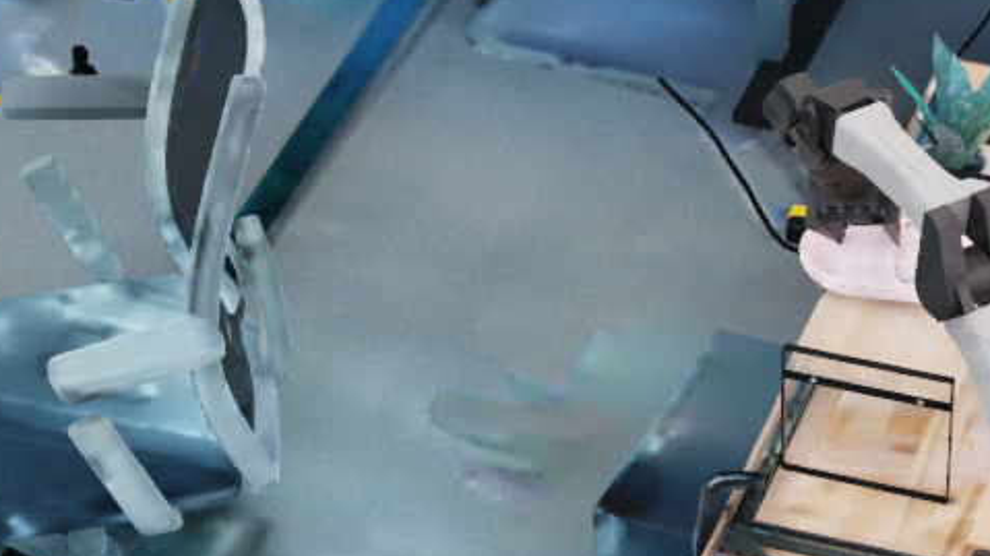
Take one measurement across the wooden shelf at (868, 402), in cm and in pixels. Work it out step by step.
Physical size ≈ 22.2 cm
Opposite edges: (855, 485), (885, 299)
Size in the image = √((885 − 855)² + (485 − 299)²) = 188 px
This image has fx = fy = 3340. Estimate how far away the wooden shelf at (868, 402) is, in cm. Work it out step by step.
Distance from the camera = focal length × physical size / size in the image = 3340 × 22.2 / 188 = 394.4 cm
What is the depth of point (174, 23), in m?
4.537
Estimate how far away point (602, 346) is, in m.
5.491
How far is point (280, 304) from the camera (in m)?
4.599
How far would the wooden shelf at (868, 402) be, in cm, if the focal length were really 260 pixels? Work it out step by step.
Distance from the camera = focal length × physical size / size in the image = 260 × 22.2 / 188 = 30.7 cm
